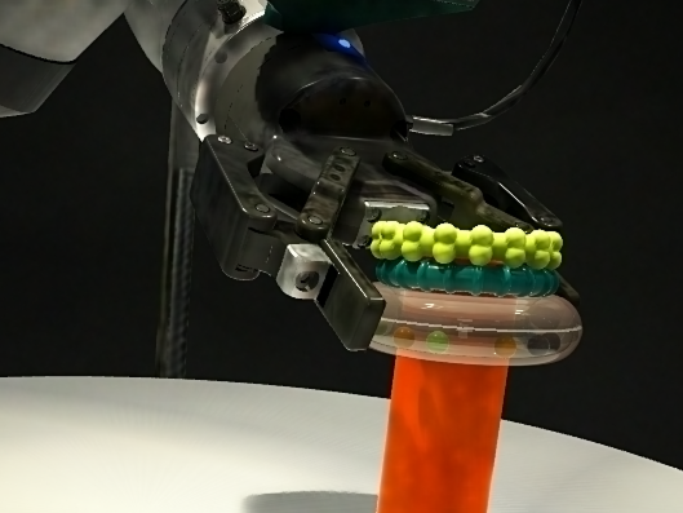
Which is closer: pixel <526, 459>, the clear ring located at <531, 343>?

The clear ring located at <531, 343> is closest.

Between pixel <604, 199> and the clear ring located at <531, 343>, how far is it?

About 129.0cm.

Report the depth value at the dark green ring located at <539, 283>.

Roughly 35.6cm from the viewpoint.

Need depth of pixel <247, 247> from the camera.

Its depth is about 37.0cm.

